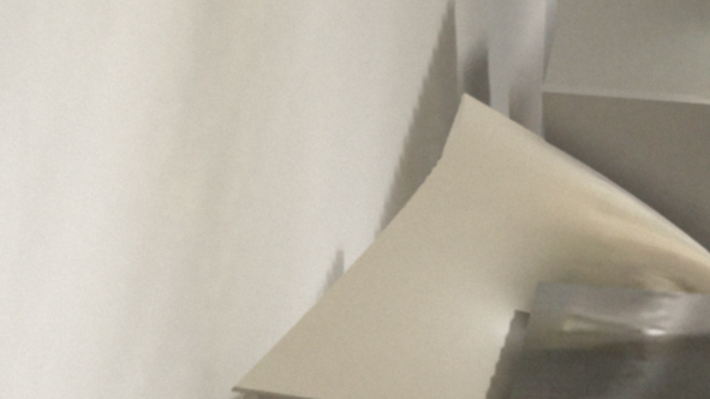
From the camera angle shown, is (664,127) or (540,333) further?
(664,127)

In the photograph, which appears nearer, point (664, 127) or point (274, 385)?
point (274, 385)

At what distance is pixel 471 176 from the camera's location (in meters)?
0.772

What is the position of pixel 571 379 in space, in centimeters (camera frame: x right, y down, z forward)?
(3.6, 3.0, 69.8)

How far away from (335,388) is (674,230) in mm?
123

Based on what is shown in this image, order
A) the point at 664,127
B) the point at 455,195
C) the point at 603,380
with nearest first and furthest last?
the point at 603,380, the point at 455,195, the point at 664,127

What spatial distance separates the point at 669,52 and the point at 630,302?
12.7cm

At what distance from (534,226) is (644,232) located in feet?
0.096

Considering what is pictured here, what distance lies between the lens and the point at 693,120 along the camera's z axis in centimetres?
81.8

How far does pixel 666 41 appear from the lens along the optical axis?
845 millimetres

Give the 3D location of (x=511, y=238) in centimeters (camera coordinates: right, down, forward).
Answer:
(2.8, 0.7, 75.4)

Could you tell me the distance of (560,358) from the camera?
2.312ft

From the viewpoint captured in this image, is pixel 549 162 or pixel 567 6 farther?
pixel 567 6

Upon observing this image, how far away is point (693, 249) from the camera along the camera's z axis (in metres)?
0.791

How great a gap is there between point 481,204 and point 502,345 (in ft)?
0.141

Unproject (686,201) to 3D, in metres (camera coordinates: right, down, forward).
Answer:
(0.065, 0.000, 0.825)

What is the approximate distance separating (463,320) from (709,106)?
107 mm

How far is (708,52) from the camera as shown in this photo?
84.0 cm

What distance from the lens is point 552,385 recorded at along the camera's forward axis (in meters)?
0.696

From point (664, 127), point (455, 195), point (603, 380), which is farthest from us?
point (664, 127)

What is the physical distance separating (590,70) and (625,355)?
0.443 ft

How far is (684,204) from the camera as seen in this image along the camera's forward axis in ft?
2.707

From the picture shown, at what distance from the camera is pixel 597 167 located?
0.825 metres
